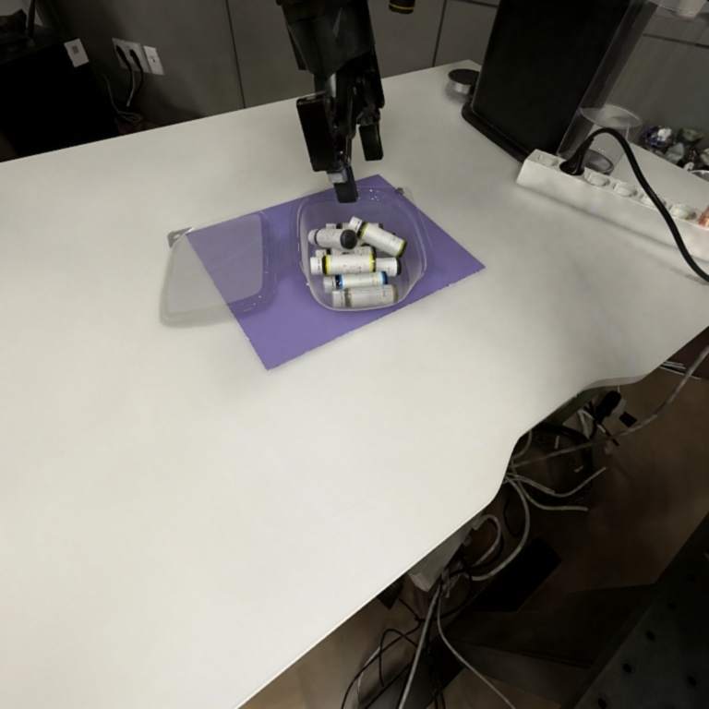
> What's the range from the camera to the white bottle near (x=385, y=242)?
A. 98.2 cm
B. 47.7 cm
B
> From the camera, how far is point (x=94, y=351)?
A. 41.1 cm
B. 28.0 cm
A
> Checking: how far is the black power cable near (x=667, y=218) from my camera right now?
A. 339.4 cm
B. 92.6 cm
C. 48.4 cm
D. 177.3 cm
C
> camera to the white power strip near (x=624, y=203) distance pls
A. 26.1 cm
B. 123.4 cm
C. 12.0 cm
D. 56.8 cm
D
